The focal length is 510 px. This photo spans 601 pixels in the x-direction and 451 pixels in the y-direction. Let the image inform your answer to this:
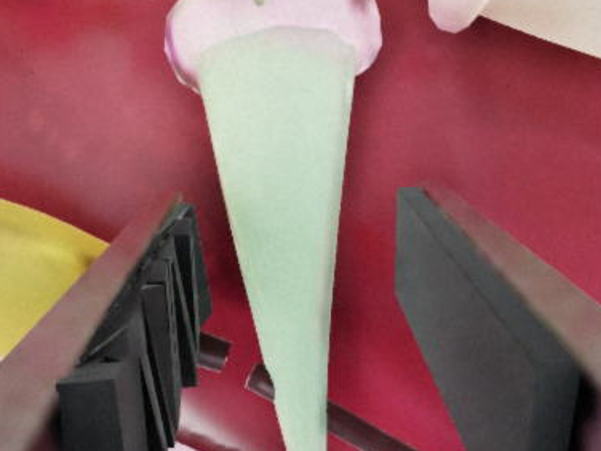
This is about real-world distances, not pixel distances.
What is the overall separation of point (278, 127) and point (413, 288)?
0.105ft

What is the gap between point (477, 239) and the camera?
59 mm

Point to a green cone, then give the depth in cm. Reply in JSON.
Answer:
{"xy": [280, 79], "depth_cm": 7.9}

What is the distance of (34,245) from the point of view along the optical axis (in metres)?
0.079

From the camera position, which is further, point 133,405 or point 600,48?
point 600,48

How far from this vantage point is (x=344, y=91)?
0.085 m

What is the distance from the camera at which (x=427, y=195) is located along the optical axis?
7.6 cm

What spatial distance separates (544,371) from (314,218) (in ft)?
0.161

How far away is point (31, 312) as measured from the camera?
79 mm

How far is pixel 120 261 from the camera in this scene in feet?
0.186

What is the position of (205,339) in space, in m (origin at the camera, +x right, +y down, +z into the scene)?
(-0.016, 0.019, 0.087)

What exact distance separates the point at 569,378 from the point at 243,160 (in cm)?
5.6

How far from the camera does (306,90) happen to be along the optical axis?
8.0cm

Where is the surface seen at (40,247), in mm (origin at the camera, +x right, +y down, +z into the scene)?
(-41, 3, 79)

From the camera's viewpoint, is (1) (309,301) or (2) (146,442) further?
(1) (309,301)

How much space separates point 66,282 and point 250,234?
30mm

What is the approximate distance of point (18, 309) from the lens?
0.255 ft

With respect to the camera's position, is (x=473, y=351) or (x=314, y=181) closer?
(x=473, y=351)
